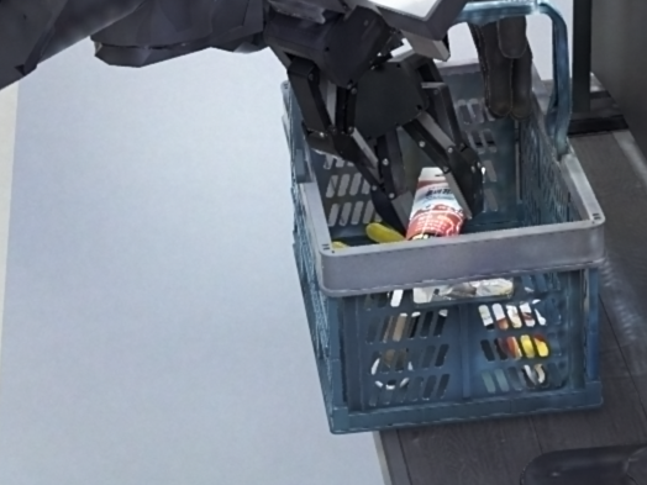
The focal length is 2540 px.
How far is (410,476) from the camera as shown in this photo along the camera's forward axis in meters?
1.76

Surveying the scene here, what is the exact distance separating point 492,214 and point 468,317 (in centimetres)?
29.3

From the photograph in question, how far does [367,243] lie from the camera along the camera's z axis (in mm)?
2057

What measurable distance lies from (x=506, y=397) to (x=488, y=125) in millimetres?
297

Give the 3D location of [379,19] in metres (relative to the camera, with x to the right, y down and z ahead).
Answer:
(0.036, -0.143, 1.625)

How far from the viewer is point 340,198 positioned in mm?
2042

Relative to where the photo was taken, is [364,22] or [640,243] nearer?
[364,22]

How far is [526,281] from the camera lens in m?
1.99

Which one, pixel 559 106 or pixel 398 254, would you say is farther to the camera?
pixel 559 106

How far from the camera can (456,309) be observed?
5.834 feet

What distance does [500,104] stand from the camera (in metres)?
1.92

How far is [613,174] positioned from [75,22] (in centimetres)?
87.1

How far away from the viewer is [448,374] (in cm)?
186.8

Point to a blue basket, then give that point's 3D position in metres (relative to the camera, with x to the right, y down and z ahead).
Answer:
(469, 370), at (0.104, 0.091, 1.800)

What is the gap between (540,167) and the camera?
1.95 metres

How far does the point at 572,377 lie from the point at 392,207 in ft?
0.67

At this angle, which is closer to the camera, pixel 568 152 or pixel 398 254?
pixel 398 254

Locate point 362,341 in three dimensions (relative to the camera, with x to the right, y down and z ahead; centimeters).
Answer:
(2.7, 6.9, 178.3)
